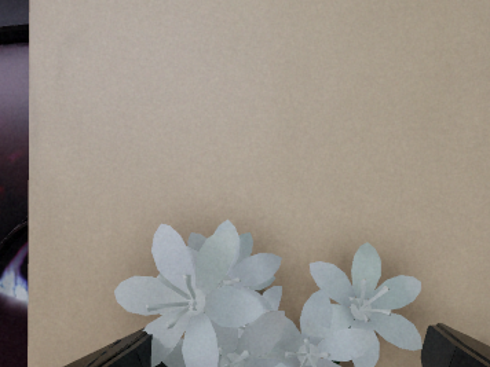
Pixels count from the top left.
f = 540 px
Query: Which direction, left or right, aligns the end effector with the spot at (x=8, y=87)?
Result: left
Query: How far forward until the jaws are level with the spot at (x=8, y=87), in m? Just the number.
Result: 0.317
